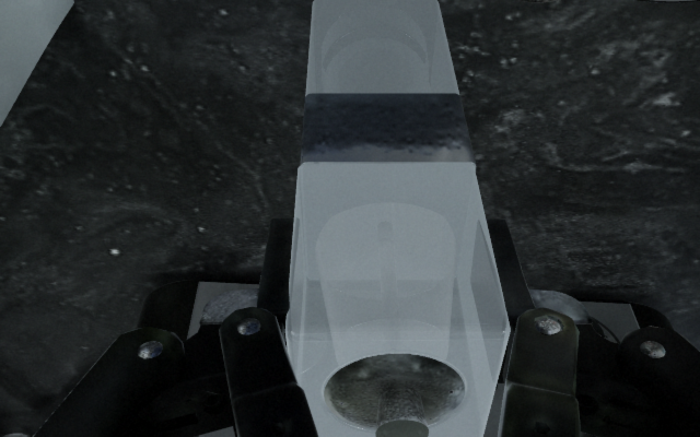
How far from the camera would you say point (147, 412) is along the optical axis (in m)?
0.129

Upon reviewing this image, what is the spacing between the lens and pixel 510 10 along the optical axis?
25.0cm

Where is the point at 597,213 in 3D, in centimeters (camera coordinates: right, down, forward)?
(11.9, -0.2, 32.2)

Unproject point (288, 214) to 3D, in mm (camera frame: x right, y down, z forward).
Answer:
(-30, -2, 321)

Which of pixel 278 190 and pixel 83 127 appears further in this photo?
pixel 278 190

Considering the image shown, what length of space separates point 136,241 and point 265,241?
2.53 inches

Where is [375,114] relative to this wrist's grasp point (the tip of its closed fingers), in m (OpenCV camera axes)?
(-0.002, -0.036, 0.012)

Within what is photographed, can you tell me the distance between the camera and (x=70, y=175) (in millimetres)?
304

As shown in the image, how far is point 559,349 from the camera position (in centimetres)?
12.6

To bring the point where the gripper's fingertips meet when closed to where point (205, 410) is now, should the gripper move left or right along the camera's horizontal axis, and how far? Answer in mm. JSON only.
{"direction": "left", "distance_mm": 38}

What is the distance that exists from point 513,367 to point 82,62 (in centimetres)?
21.5

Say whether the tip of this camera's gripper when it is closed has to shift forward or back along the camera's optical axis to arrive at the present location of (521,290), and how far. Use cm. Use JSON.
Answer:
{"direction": "back", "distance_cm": 3.3}

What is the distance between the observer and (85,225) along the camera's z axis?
32.6cm

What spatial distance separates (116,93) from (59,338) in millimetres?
181

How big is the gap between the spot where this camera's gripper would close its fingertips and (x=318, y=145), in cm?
3.2

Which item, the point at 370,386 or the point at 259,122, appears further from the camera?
the point at 259,122

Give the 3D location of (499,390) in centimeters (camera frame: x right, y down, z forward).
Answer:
(6.7, 7.8, 30.2)

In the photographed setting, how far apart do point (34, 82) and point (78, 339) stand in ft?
0.575

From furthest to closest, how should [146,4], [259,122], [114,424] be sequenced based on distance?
1. [259,122]
2. [146,4]
3. [114,424]

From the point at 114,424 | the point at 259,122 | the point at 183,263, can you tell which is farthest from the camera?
the point at 183,263

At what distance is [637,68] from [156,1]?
18.8 centimetres

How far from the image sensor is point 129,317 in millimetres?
375

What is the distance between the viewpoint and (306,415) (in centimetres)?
10.7

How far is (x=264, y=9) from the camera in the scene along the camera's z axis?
0.817ft

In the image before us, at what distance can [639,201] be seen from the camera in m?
0.317

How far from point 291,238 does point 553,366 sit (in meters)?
0.067
